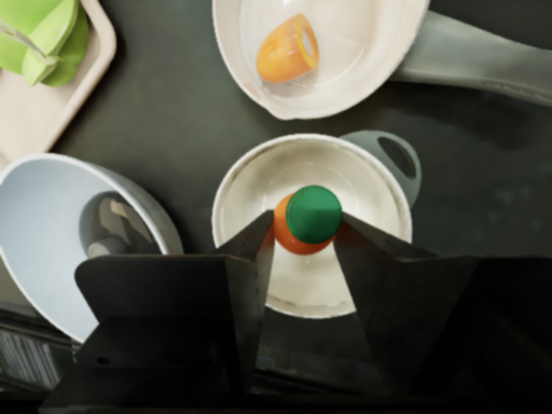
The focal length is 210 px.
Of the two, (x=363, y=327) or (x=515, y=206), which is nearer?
(x=363, y=327)

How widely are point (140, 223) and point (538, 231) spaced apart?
318 mm

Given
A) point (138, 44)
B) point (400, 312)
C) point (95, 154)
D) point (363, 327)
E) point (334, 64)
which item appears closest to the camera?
point (400, 312)

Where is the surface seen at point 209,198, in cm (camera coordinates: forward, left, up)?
(19.5, 6.2, 0.8)

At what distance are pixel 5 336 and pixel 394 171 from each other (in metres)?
0.625

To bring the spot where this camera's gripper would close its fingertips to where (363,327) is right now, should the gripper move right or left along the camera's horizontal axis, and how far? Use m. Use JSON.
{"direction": "right", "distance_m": 0.020}

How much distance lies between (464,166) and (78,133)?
33.6 centimetres

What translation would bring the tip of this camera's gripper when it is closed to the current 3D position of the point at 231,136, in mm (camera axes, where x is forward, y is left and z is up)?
(62, 50, 65)

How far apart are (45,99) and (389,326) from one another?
1.049 feet

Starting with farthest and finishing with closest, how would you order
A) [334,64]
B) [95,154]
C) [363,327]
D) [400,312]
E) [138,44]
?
[95,154], [138,44], [334,64], [363,327], [400,312]

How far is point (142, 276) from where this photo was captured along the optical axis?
0.125ft

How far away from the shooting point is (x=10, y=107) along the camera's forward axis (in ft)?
0.688

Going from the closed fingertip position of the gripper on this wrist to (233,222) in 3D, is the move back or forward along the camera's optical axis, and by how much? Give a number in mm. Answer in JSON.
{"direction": "forward", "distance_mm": 43}

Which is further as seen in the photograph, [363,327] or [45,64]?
[45,64]

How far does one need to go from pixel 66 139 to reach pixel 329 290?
0.951 feet

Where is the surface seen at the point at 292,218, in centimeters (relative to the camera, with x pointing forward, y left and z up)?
(8.4, -0.7, -0.5)

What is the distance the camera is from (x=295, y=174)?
0.550 feet

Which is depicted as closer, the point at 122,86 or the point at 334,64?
the point at 334,64

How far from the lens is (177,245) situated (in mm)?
177

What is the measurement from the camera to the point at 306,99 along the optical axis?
0.486ft

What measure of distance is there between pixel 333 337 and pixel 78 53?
0.344 m

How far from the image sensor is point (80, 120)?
0.202 metres

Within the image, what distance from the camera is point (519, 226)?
0.482ft

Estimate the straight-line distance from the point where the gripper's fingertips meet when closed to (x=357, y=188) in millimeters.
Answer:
72

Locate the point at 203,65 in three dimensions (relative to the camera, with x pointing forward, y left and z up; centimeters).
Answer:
(16.3, 5.7, 11.1)

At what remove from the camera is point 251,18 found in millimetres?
142

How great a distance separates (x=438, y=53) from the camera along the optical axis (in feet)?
0.359
